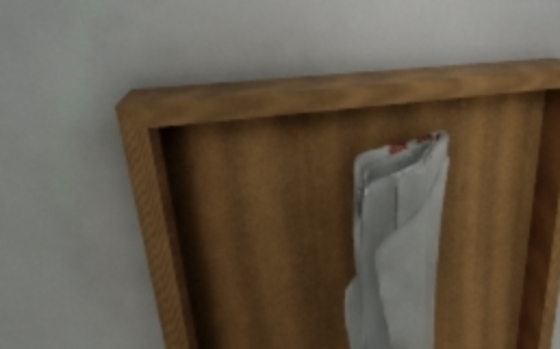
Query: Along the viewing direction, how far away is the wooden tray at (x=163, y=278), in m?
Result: about 0.170m
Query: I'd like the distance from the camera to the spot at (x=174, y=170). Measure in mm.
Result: about 172mm
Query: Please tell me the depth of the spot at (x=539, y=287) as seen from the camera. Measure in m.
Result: about 0.203m
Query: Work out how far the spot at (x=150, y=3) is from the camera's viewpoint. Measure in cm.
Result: about 15.6cm
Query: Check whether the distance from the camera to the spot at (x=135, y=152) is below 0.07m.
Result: no
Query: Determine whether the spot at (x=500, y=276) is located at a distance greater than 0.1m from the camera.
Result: yes
